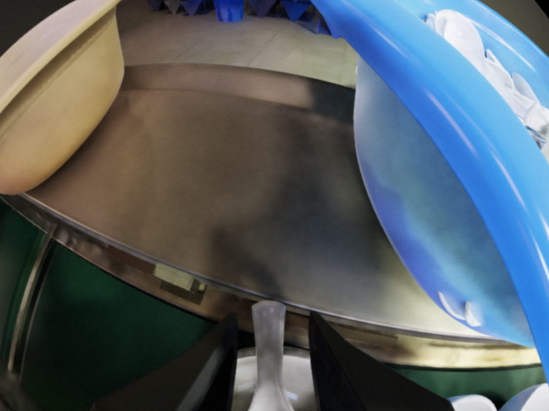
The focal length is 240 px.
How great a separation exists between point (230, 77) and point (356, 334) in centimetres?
23.9

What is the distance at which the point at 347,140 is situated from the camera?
178 millimetres

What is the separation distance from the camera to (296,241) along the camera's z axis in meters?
0.137

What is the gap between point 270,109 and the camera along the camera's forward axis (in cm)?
19.2

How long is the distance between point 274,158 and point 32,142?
0.187 meters

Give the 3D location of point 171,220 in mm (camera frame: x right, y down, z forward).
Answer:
(-65, 9, 140)

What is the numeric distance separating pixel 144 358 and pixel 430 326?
0.194 m

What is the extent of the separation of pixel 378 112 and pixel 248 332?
149mm

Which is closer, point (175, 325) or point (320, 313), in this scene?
point (320, 313)

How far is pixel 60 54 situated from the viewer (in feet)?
0.286

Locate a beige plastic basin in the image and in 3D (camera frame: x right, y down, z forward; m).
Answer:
[36, 79], at (-0.146, -0.083, 0.080)

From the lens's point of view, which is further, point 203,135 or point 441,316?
point 203,135

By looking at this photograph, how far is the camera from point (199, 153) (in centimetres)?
16.6

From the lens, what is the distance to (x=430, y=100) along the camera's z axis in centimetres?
2.7

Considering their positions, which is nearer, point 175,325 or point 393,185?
point 393,185

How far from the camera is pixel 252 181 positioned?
15.6cm

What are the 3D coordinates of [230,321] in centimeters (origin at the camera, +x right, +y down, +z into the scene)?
(-1.7, 4.6, 8.7)

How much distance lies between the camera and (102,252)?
0.537 ft
